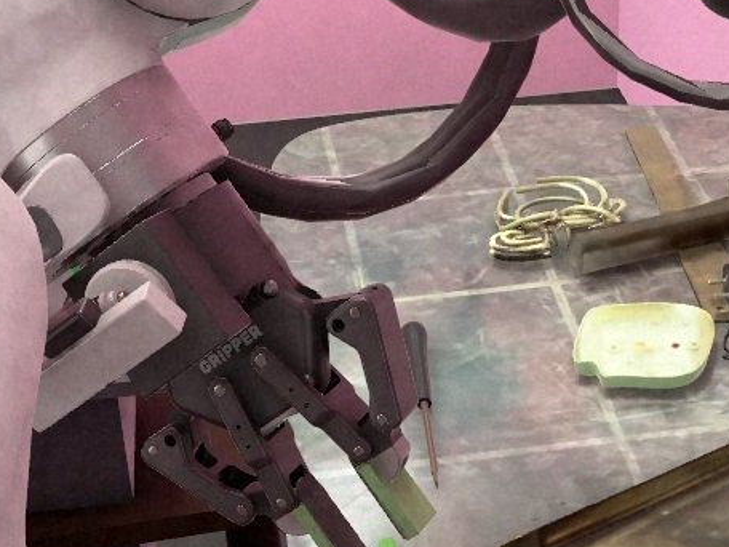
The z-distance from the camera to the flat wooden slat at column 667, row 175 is 1.44m.
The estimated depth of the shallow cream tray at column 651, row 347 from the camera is 1.22m.
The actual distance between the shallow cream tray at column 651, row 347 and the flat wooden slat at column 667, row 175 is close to 0.26m.
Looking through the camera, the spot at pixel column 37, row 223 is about 0.74m away.
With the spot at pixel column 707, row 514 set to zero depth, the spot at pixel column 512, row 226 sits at 0.28m.
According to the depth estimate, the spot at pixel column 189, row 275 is 0.73m from the camera.
